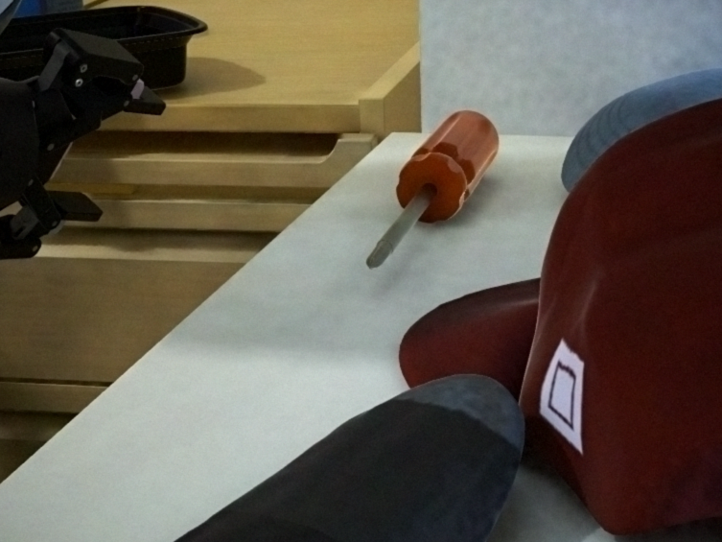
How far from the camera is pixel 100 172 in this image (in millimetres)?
1166

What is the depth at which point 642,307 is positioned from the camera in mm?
413

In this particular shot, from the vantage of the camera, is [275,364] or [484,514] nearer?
[484,514]

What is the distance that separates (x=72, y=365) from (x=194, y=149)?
18.2 cm

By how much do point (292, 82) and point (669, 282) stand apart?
2.697 ft

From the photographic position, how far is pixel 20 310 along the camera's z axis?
3.980 feet

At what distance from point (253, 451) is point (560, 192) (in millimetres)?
299

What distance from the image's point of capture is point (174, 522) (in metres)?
0.435

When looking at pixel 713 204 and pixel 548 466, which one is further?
pixel 548 466

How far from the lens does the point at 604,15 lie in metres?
0.818

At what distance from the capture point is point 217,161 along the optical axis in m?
1.145

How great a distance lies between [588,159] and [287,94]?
50.1cm

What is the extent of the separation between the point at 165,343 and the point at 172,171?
599 millimetres

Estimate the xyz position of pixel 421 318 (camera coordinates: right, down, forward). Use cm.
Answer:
(2.1, 1.6, 57.4)

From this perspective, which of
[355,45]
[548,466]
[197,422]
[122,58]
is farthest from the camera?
[355,45]

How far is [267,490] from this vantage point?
42.0cm

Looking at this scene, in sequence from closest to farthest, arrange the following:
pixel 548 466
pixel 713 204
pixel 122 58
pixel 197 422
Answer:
pixel 713 204
pixel 548 466
pixel 197 422
pixel 122 58

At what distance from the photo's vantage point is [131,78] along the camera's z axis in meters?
0.950

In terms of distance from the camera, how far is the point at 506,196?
2.409 ft

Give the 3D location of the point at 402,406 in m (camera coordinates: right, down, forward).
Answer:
(0.011, 0.036, 0.450)

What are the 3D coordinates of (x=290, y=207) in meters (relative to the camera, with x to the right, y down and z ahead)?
(-0.048, -0.043, 1.143)

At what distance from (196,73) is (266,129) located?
0.451 feet

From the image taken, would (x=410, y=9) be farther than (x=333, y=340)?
Yes
